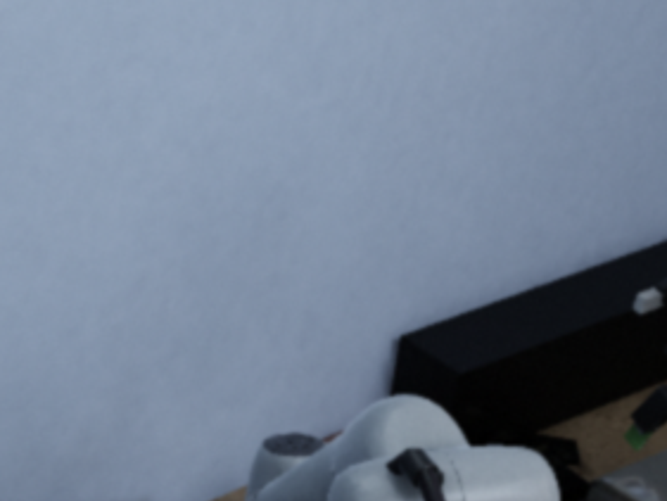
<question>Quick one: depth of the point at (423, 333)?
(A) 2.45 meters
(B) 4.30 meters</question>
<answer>B</answer>
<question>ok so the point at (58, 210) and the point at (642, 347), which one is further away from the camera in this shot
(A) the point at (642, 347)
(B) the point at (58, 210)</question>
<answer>A</answer>
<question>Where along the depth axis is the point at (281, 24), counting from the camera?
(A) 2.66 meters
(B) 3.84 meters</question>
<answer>B</answer>
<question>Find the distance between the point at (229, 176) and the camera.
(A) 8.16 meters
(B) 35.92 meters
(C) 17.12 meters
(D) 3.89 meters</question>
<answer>D</answer>
